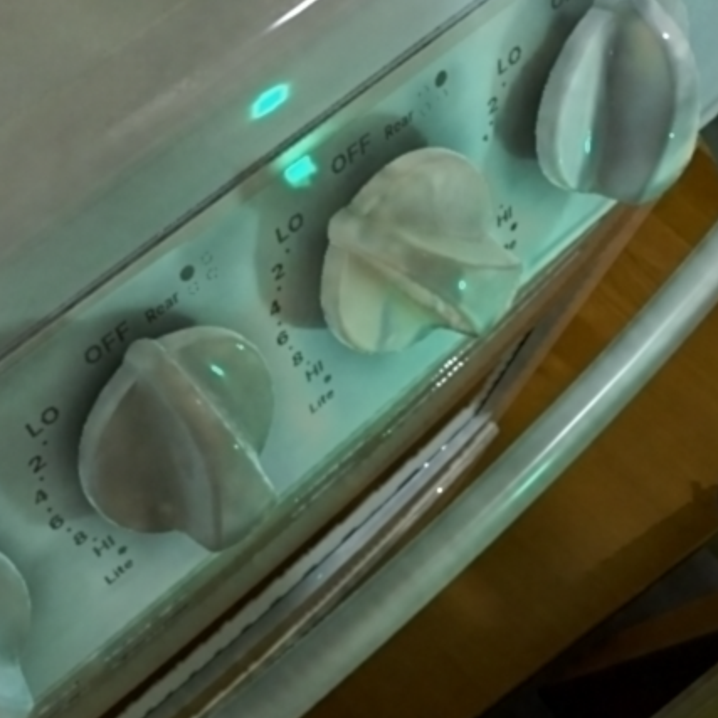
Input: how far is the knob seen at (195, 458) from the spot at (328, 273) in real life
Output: 0.05 m
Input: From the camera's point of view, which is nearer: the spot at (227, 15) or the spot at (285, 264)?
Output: the spot at (227, 15)
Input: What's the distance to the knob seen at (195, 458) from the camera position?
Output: 0.20 m
